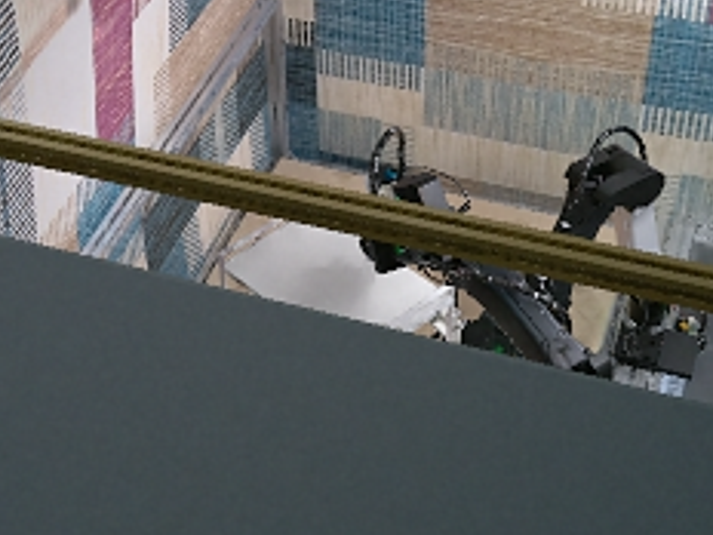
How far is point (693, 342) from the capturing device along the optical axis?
260.3cm

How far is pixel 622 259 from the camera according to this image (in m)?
1.350

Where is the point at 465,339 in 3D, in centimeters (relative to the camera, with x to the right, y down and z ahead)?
(16.4, 10.9, 234.2)

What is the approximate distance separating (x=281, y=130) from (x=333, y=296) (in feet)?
2.740

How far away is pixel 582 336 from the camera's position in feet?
8.624

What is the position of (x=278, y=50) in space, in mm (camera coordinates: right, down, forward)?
(-150, -417, 2842)

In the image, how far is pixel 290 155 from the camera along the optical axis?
3046 millimetres

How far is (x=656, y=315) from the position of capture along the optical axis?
101.62 inches

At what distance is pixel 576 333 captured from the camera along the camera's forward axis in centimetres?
263.4

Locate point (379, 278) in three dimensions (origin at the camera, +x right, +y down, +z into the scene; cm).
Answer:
(3.2, 1.5, 224.3)

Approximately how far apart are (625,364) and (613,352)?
0.030 m

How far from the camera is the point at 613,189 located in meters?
2.266

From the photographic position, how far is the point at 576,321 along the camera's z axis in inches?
104.53

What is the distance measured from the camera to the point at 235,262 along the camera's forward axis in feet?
7.435
